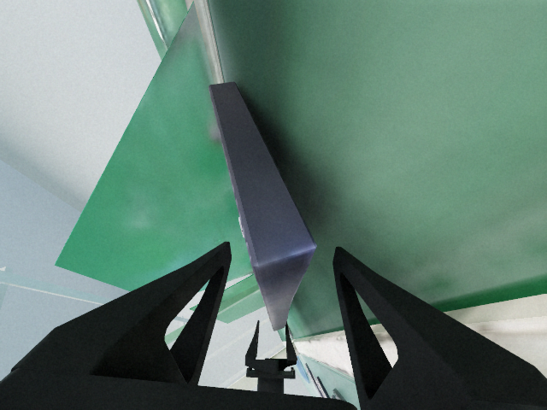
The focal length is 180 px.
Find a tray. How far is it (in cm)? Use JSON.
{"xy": [276, 251], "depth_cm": 8.1}
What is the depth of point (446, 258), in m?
0.076
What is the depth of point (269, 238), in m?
0.085
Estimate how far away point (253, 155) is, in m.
0.123
